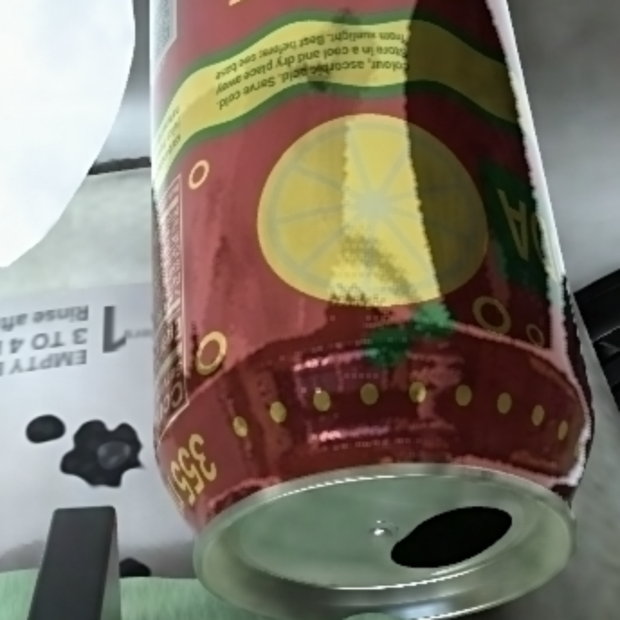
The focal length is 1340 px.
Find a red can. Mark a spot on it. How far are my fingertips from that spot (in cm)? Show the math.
Where the fingertips would meet: at (460, 516), depth ≈ 16.9 cm
Red can: at (345, 103), depth ≈ 19.8 cm
Ahead = object depth − fingertip depth = 19.8 − 16.9 = 2.9 cm
Right of the fingertips ≈ -1.1 cm
Down from the fingertips ≈ -5.7 cm
Distance = √(ahead² + right² + down²) = √(2.9² + (-1.1)² + (-5.7)²) = 6.5 cm
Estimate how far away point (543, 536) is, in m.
0.198
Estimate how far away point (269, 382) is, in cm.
17.9
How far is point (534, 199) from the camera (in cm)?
20.3
